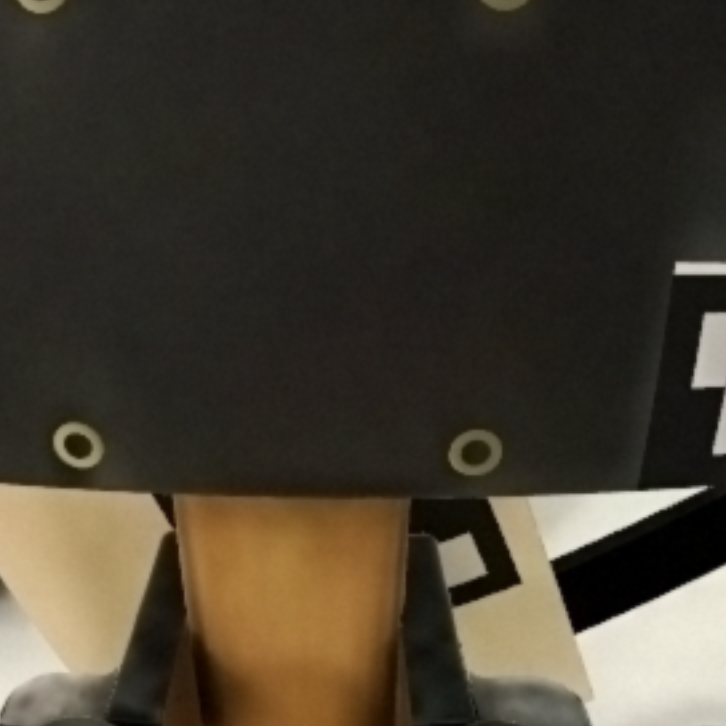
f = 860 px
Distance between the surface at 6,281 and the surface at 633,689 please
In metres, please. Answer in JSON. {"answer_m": 0.240}
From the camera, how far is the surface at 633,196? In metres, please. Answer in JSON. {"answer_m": 0.060}
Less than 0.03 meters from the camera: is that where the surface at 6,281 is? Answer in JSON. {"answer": false}
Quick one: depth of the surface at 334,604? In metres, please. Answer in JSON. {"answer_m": 0.086}
